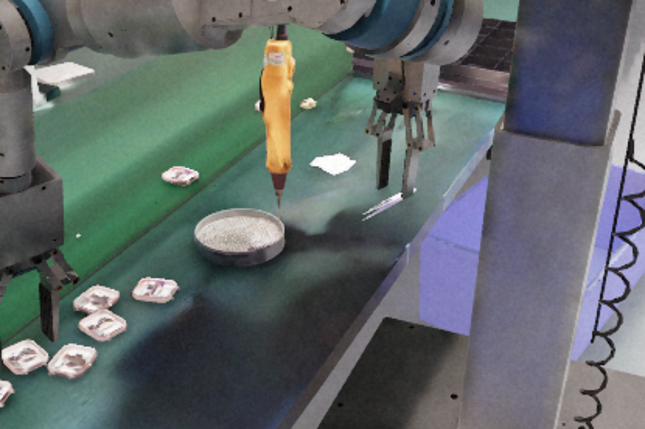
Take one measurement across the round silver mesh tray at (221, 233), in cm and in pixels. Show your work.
Real size ≈ 12.1 cm
Edge pixels: (194, 237), (284, 237)
Apparent size = 284 − 194 = 90 px
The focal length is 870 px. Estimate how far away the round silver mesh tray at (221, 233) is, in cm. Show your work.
Distance = focal length × real size / apparent size = 870 × 12.1 / 90 = 117.0 cm
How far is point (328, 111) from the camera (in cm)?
154.5
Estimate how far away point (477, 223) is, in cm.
238.4
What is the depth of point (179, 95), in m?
1.582
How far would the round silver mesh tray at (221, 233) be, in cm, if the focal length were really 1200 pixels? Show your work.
Distance = focal length × real size / apparent size = 1200 × 12.1 / 90 = 161.3 cm
